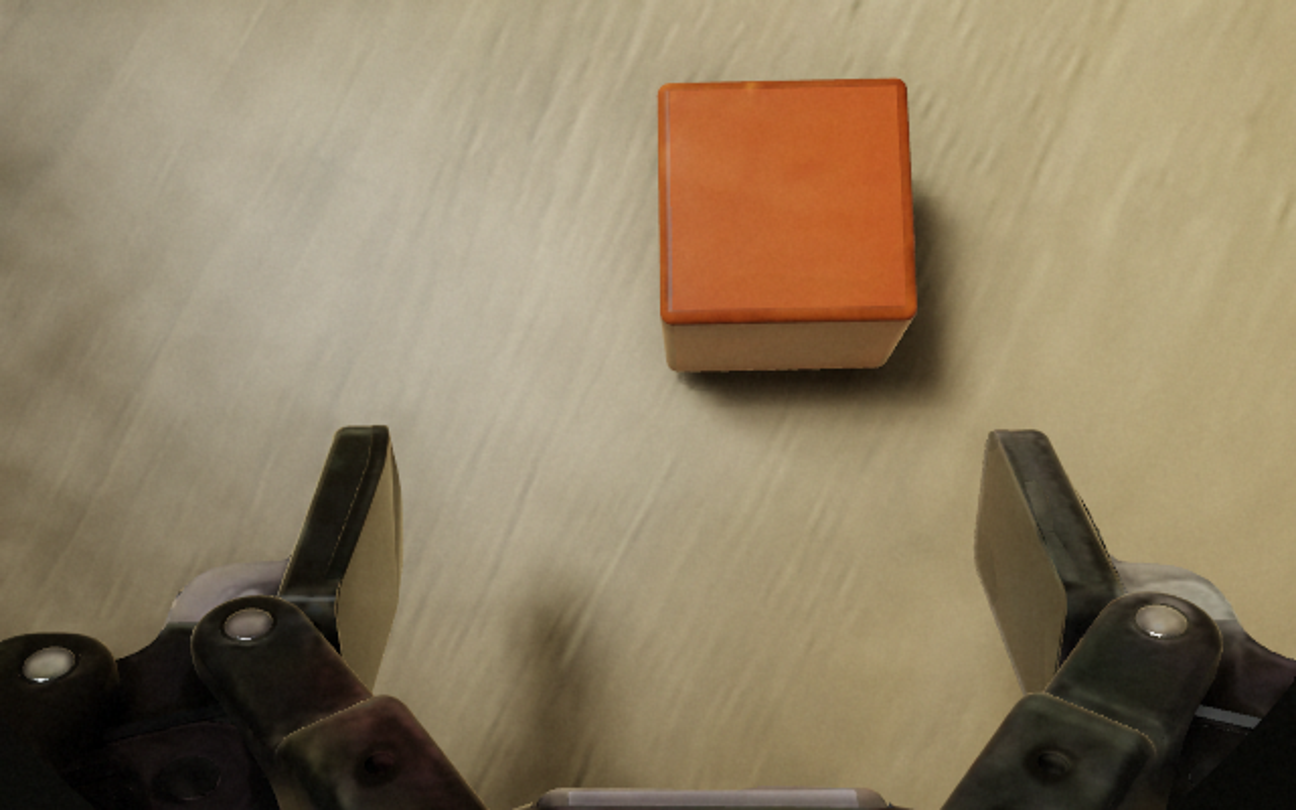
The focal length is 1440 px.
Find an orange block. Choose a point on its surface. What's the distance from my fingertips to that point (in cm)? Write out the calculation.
Where the fingertips would meet: pixel (691, 448), depth ≈ 19.9 cm
Orange block: pixel (782, 201), depth ≈ 22.1 cm
Ahead = object depth − fingertip depth = 22.1 − 19.9 = 2.2 cm
Right of the fingertips ≈ 1.5 cm
Down from the fingertips ≈ -3.7 cm
Total distance = √(ahead² + right² + down²) = √(2.2² + 1.5² + (-3.7)²) = 4.6 cm
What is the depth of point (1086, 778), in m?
0.120
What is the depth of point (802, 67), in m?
0.267
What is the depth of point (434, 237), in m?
0.264
